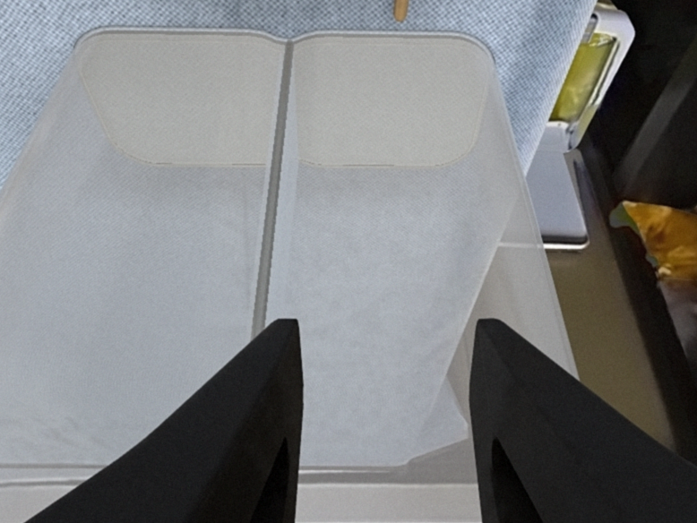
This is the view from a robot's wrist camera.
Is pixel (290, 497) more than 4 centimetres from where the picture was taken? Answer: Yes.
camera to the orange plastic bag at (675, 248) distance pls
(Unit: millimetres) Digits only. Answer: 710
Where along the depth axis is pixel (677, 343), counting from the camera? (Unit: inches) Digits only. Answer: 26.4
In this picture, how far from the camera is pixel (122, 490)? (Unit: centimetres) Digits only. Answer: 3.9
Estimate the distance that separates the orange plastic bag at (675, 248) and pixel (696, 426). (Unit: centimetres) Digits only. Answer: 21.4
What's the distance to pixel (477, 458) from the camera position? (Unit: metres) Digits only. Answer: 0.077
